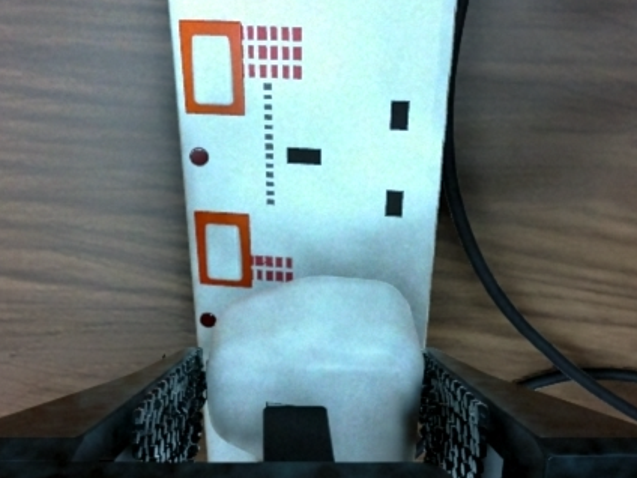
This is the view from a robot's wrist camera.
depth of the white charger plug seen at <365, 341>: 6 inches
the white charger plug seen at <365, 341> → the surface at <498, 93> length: 3 inches
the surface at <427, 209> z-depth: 6 inches
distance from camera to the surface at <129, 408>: 4 inches
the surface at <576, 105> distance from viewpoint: 7 inches
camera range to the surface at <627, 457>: 4 inches
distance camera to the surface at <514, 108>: 7 inches
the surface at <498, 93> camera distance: 7 inches
